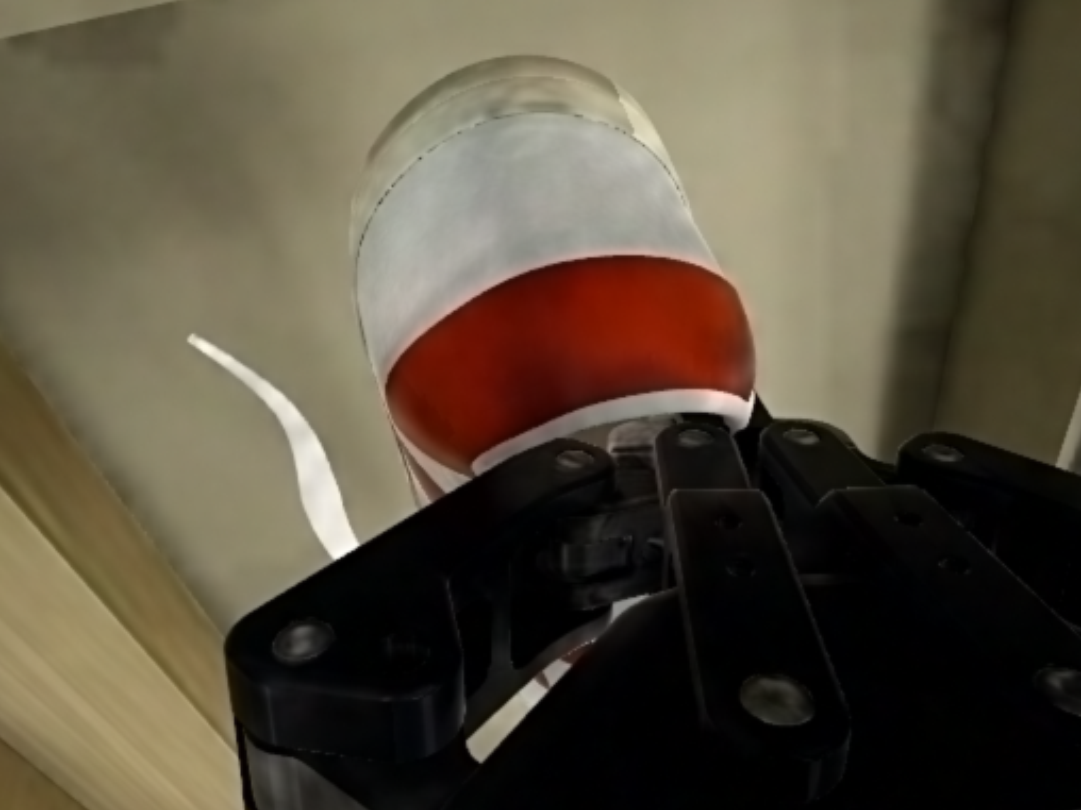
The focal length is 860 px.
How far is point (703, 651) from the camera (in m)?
0.076
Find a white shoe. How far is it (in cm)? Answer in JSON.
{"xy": [552, 313], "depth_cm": 10.8}
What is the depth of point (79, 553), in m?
0.245
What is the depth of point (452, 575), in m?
0.095
